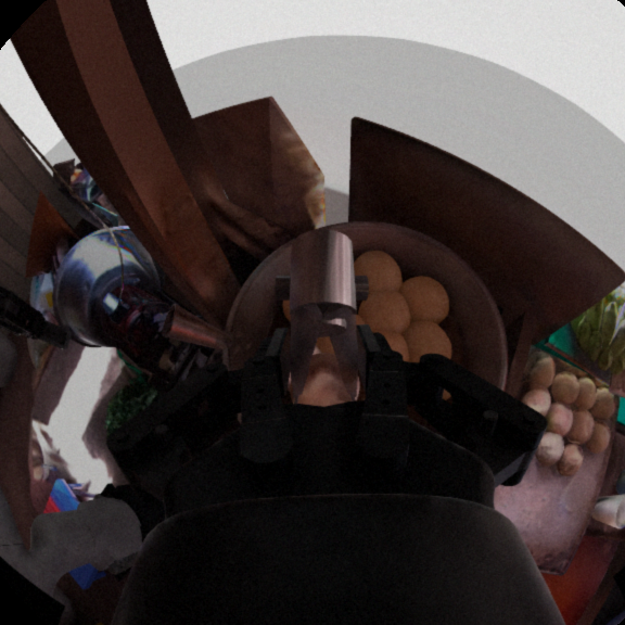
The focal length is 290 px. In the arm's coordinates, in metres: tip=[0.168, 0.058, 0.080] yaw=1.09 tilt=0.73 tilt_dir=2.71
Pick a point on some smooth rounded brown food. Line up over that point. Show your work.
Smooth rounded brown food: pixel (385, 303)
Where the gripper would land: (332, 389)
Gap right in the picture ≈ 0.078 m
Gap up in the picture ≈ 0.124 m
Picture right, in the arm's axes = (cos(yaw), sin(yaw)) = (cos(1.09), sin(1.09)) = (0.462, 0.887)
Picture up, in the arm's axes = (-sin(yaw), cos(yaw)) = (-0.887, 0.462)
Move = gap right × picture right + gap up × picture up = 0.078 × (0.462, 0.887) + 0.124 × (-0.887, 0.462) = (-0.074, 0.126) m
Target = tip + move = (0.168, 0.058) + (-0.074, 0.126) = (0.094, 0.184) m
Length of the move = √((-0.074)² + 0.126²) = 0.146 m
Lined up before the move (within 0.02 m)? 0.146 ≥ 0.02, so no
